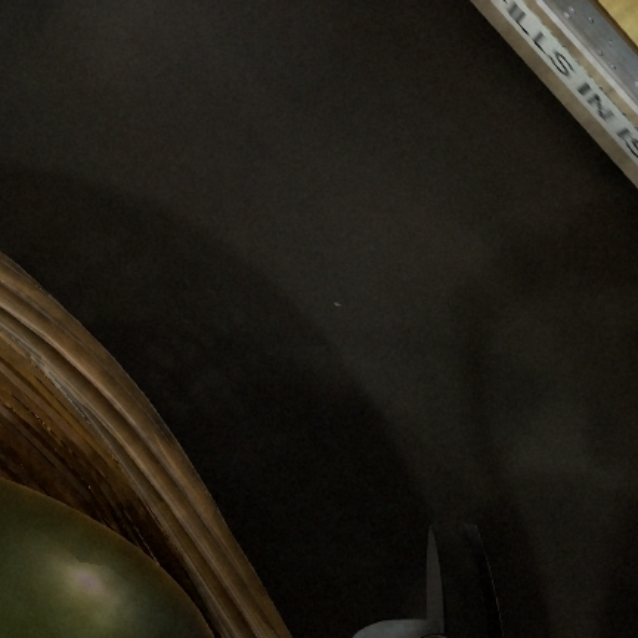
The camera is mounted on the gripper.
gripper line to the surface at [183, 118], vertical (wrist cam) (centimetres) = up by 7
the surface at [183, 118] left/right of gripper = left
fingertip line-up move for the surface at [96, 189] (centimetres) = left by 8, up by 6
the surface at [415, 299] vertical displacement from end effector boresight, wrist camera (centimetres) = up by 4
